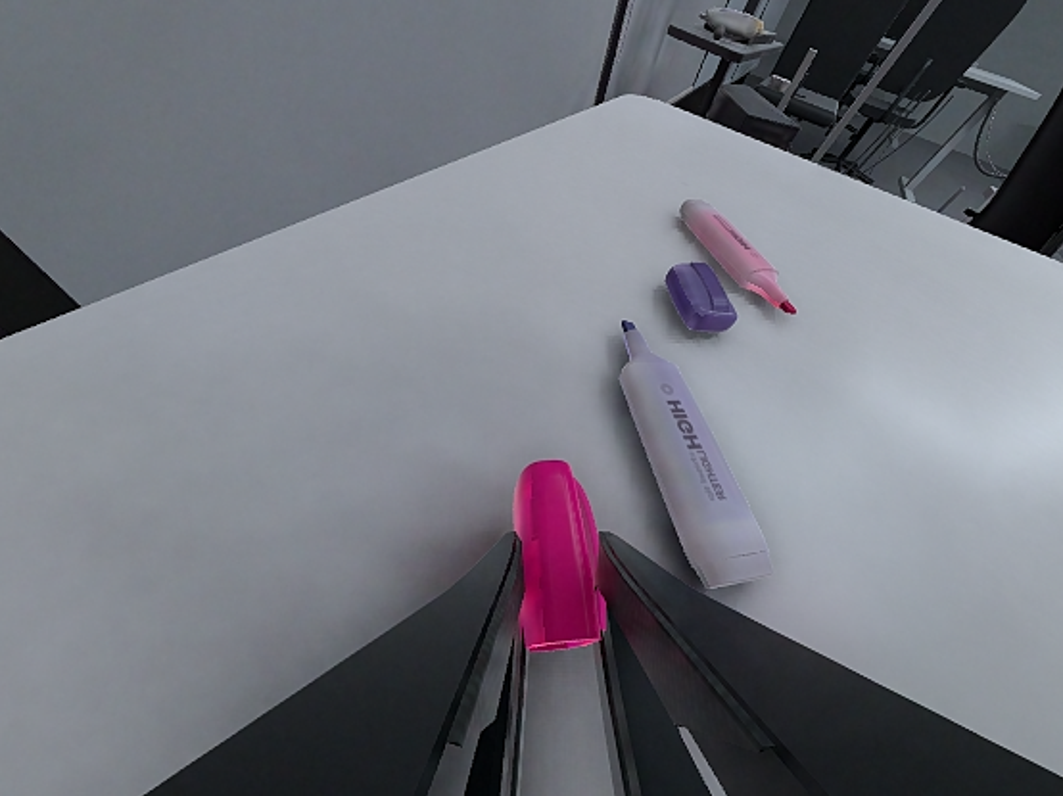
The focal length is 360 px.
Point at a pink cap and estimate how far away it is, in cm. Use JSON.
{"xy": [568, 518], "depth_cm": 7.4}
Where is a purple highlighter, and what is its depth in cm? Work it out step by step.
Position in the image: (647, 384)
Edge pixels: (652, 470), (715, 438)
Span in pixels = sqrt((715 - 652)**2 + (470 - 438)**2) = 71 px
True span ~ 2.5 cm
Depth = focal length * true span / span in pixels = 360 * 2.5 / 71 = 12.7 cm
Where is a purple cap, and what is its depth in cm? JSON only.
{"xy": [691, 296], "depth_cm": 17.2}
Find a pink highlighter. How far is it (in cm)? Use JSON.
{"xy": [737, 246], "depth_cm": 21.1}
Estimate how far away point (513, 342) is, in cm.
15.1
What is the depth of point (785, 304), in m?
0.19
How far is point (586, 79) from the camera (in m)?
1.10
